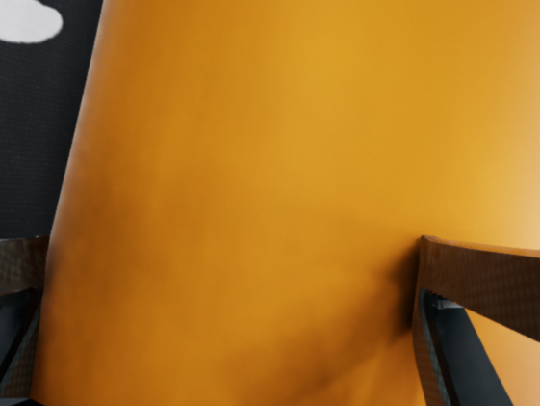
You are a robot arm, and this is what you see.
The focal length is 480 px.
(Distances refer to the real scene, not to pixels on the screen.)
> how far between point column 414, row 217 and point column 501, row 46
Taking depth into account, point column 414, row 217 and point column 501, row 46 are 1.7 in apart.
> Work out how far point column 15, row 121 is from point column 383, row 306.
distance from point column 15, row 121 to point column 383, row 306 is roughly 5.7 in
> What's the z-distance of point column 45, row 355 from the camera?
Relative to the camera, point column 45, row 355 sits at a depth of 3.3 in.
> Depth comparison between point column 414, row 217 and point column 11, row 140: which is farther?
Out of point column 414, row 217 and point column 11, row 140, the one further from the camera is point column 11, row 140.
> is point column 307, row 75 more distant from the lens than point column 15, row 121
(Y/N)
N.
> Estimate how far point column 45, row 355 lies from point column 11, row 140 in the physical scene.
Measured in 3D, the distance from point column 11, row 140 to point column 45, row 355 is 4.4 in.
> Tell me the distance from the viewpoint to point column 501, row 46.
Point column 501, row 46 appears at a camera distance of 4.0 in.
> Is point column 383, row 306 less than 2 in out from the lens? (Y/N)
N.
